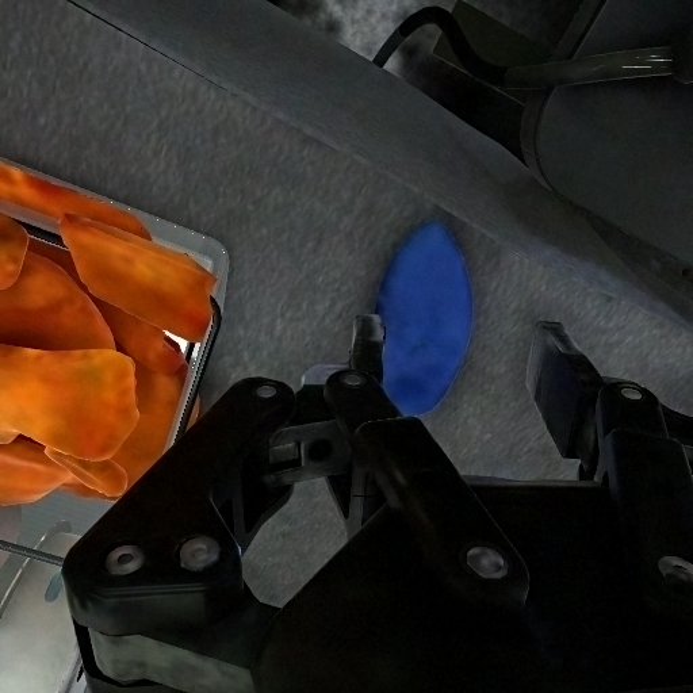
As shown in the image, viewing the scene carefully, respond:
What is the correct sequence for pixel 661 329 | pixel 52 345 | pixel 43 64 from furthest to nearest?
pixel 661 329 → pixel 43 64 → pixel 52 345

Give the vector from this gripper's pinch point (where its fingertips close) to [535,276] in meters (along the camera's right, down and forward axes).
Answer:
(0.028, -0.022, 0.008)

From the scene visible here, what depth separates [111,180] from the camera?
0.171 m

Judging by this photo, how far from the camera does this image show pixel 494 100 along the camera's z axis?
0.830 meters

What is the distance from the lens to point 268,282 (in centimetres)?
18.5

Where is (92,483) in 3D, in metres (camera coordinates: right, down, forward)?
(-0.068, 0.037, 0.154)

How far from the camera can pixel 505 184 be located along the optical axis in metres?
0.223

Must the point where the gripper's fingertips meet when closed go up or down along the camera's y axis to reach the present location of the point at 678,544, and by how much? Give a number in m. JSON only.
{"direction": "down", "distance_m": 0.027}

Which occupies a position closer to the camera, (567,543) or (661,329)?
(567,543)

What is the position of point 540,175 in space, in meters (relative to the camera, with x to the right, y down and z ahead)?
(0.059, -0.052, 0.174)

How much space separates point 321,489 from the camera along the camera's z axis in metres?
0.222

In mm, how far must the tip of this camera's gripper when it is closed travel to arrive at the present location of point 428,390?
28

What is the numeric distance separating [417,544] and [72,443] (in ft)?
0.290

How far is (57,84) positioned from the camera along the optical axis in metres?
0.160

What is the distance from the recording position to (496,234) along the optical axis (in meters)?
0.177

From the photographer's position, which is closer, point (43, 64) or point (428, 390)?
point (43, 64)

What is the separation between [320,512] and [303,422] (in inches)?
4.63

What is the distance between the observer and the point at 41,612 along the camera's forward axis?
0.583 feet

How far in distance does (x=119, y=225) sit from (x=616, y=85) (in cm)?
13.8

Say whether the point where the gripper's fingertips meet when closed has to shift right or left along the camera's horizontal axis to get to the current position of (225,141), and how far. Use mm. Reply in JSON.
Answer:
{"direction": "left", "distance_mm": 67}

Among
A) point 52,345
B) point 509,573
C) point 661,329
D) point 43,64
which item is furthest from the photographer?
point 661,329

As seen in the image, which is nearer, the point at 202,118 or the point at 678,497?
the point at 678,497

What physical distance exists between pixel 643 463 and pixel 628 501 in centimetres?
1.1

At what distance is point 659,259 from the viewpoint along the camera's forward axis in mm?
928

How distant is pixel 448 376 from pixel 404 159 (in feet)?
0.239

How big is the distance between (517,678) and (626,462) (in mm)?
44

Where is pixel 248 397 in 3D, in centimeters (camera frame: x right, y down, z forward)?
(-2.0, 1.0, 11.7)
